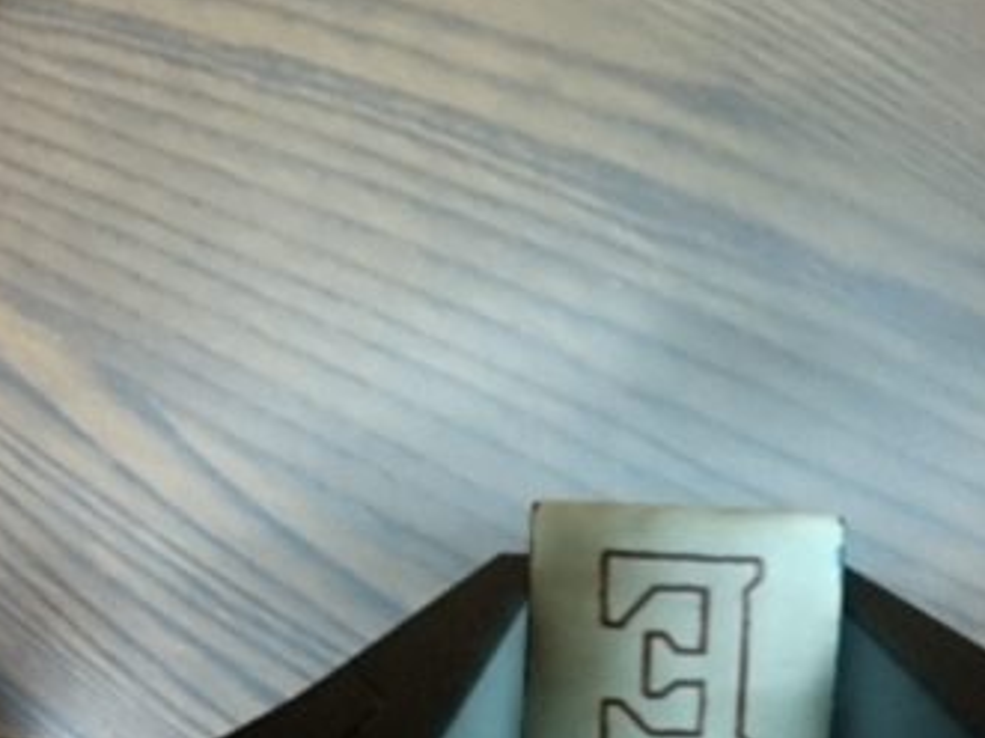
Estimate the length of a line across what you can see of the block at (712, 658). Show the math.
Physical size ≈ 3.0 cm
Edge pixels: (524, 651), (838, 664)
Apparent size = sqrt((838 - 524)^2 + (664 - 651)^2) = 314 px
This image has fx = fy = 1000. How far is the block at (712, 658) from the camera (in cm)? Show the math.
Depth = focal length * physical size / apparent size = 1000 * 3.0 / 314 = 9.6 cm
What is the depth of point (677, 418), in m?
0.20
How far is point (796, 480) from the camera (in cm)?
19.9
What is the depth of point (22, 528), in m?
0.20
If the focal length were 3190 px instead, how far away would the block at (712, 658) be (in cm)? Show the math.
Depth = focal length * physical size / apparent size = 3190 * 3.0 / 314 = 30.5 cm
